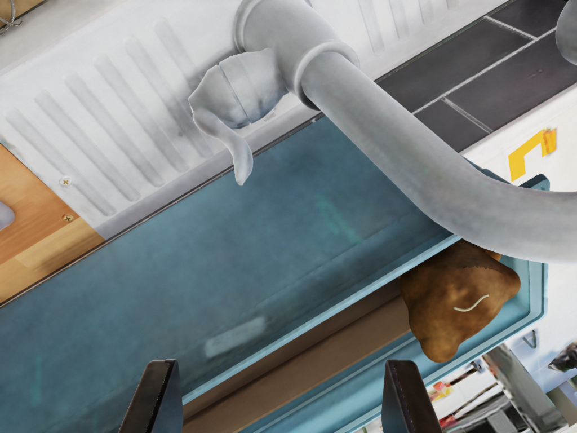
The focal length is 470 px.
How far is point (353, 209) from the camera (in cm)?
19.8
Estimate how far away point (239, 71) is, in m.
0.22
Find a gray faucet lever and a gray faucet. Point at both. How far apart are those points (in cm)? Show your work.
Gray faucet lever: at (231, 101), depth ≈ 22.1 cm
Gray faucet: at (444, 187), depth ≈ 13.6 cm
Gap in the image plane ≈ 8.5 cm
Depth gap = 22.1 − 13.6 = 8.5 cm
Straight-line distance = √(gap in the image plane² + depth gap²) = √(8.5² + 8.5²) = 12.0 cm
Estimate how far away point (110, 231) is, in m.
0.31
